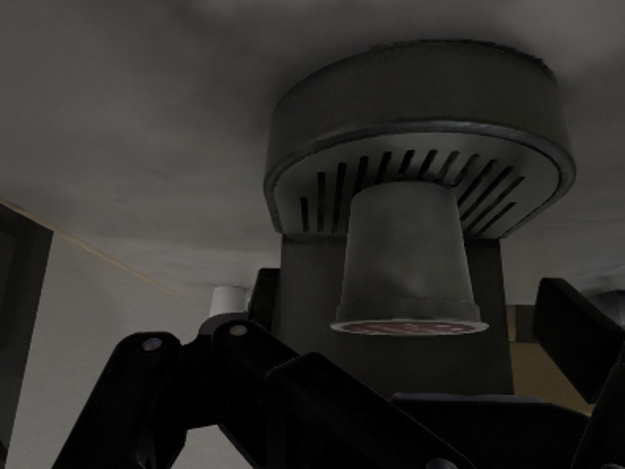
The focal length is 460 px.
How much distance separates the camera from the coffee maker drip tray located at (401, 125)?
[A] 11.9 cm
[B] 25.1 cm
[C] 111.7 cm
[D] 53.0 cm
A
The spot at pixel (30, 87) and the spot at pixel (248, 453): which one is nearer to the camera?
[A] the spot at pixel (30, 87)
[B] the spot at pixel (248, 453)
B
Find the depth of the white cup located at (417, 236).
[A] 13.9 cm
[B] 7.7 cm
A
Of the spot at pixel (98, 158) and the spot at pixel (152, 13), is the latter farther from the camera?
[A] No
[B] Yes
A
Tell me how much more distant the spot at pixel (621, 269) is than the spot at pixel (313, 35).
[A] 40.3 cm
[B] 62.9 cm
[C] 25.9 cm
C
